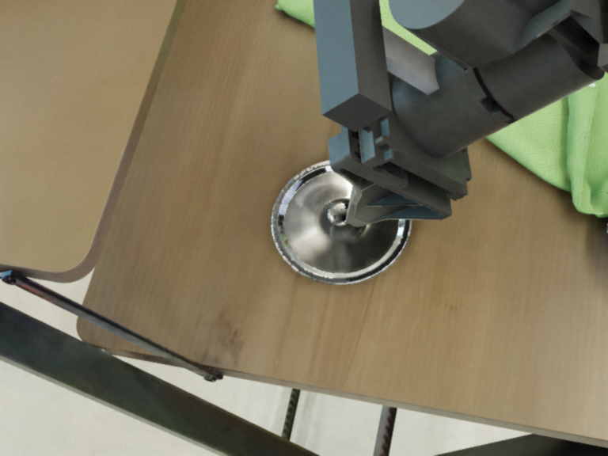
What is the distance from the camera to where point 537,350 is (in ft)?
1.988

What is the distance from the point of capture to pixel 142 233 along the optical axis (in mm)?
671

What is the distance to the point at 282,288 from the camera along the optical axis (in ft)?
2.106

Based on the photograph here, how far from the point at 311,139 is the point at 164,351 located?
196 millimetres

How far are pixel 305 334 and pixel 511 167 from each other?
0.620ft

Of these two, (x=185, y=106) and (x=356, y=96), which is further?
(x=185, y=106)

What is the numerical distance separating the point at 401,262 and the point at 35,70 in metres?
0.269

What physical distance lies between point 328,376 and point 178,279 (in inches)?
4.97

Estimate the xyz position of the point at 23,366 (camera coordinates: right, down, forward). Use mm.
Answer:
(-176, 87, 591)

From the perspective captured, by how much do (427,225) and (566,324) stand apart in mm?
114

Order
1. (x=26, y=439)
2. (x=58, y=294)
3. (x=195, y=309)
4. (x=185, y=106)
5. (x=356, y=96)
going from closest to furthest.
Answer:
1. (x=356, y=96)
2. (x=58, y=294)
3. (x=195, y=309)
4. (x=185, y=106)
5. (x=26, y=439)

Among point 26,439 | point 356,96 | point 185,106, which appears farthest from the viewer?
point 26,439

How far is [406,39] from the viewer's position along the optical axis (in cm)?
71.8

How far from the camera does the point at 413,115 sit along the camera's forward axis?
1.741 ft

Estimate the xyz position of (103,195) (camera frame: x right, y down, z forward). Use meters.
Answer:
(-0.115, -0.019, 0.539)

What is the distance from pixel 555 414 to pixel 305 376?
6.27 inches

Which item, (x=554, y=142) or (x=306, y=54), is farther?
(x=306, y=54)

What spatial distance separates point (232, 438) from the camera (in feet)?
2.330

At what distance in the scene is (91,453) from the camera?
1.323 m

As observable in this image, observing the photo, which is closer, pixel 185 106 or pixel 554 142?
pixel 554 142

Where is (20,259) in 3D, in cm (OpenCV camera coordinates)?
(-15.8, 1.7, 52.6)

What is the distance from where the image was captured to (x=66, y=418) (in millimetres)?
1348

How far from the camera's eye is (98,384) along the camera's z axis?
0.627 m
